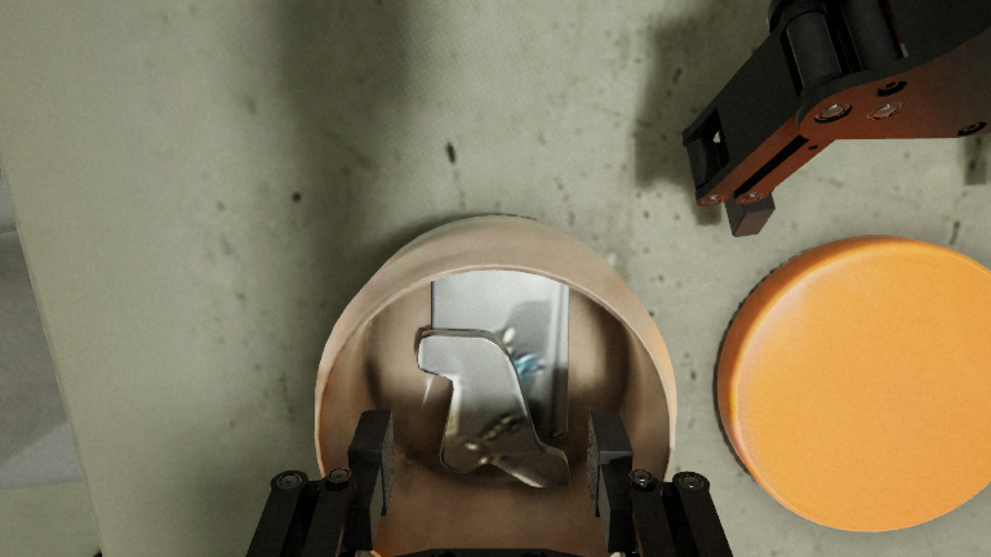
1. At what distance from the camera does the silver metal plate at (521, 371) appear? Roughly is fine. Reply in plain English.
The silver metal plate at (521, 371) sits about 0.22 m away.
2. am i left of the surface at (582, 3)
Reply YES or NO.
YES
3. Give the lateral move that would center the gripper on the silver metal plate at (521, 371). Roughly is fine. Reply in plain English.
About 0.01 m right, I think.
4. In this wrist-cam shot, is the surface at (826, 415) on the left or the right side of the fingers? Reply in plain English.
For the surface at (826, 415), it's right.
5. I want to point straight at the surface at (582, 3). In my camera view, up or down? Reply in plain English.
Up, in the camera frame.
6. Tool tip moves 0.02 m along its heading. Still short of the surface at (826, 415) afterwards? Reply YES or NO.
YES
